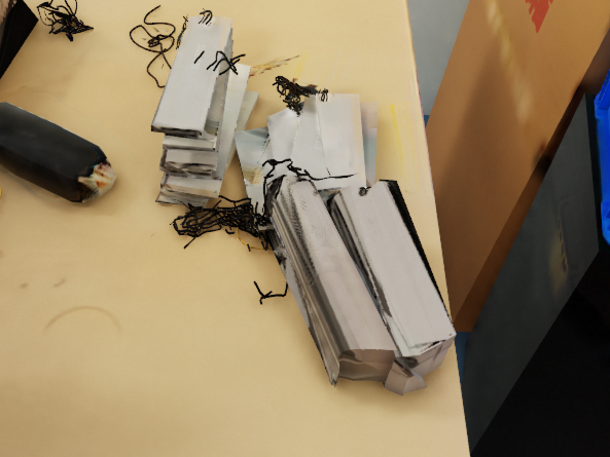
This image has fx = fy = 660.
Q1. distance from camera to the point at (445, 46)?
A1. Approximately 1.649 metres.

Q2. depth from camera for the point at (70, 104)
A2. Roughly 0.581 metres.

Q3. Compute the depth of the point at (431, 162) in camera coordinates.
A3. 1.569 metres from the camera.

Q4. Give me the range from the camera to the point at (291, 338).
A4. 0.441 metres.

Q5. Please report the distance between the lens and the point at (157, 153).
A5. The depth is 0.549 metres.

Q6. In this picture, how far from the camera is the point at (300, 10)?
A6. Close to 0.713 metres.

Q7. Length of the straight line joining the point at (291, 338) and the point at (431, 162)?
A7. I'd say 1.195 metres.

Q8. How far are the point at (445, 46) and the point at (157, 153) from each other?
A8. Roughly 1.265 metres in a straight line.

